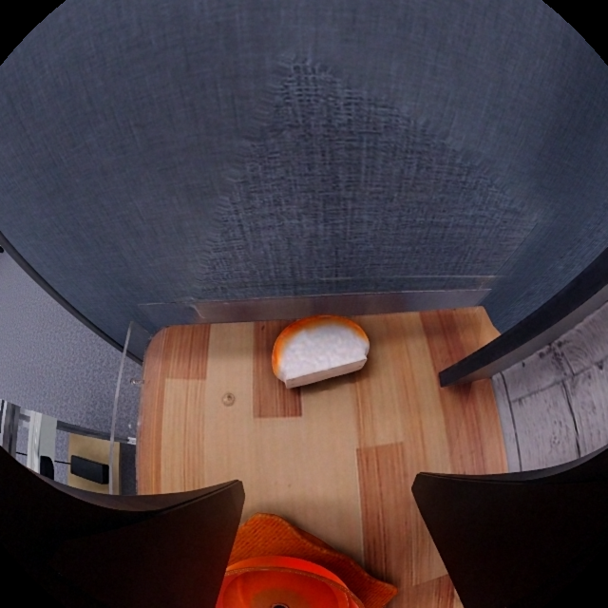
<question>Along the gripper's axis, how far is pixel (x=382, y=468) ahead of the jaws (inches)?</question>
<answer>1.4 in</answer>
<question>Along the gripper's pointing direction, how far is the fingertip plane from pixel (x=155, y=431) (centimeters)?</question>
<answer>4.8 cm</answer>
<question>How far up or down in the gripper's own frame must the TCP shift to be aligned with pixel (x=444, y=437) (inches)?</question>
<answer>Down by 0.8 in</answer>
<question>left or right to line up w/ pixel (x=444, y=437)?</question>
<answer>Right</answer>
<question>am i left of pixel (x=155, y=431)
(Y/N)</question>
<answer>N</answer>
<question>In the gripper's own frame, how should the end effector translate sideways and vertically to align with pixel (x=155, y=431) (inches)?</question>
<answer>Left by 4.2 in; down by 0.7 in</answer>
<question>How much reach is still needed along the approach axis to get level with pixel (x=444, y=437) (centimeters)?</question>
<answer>4.7 cm</answer>
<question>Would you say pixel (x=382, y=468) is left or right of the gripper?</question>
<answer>Right</answer>
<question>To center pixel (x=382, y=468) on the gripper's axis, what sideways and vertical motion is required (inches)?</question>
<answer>Right by 1.4 in; down by 1.2 in</answer>
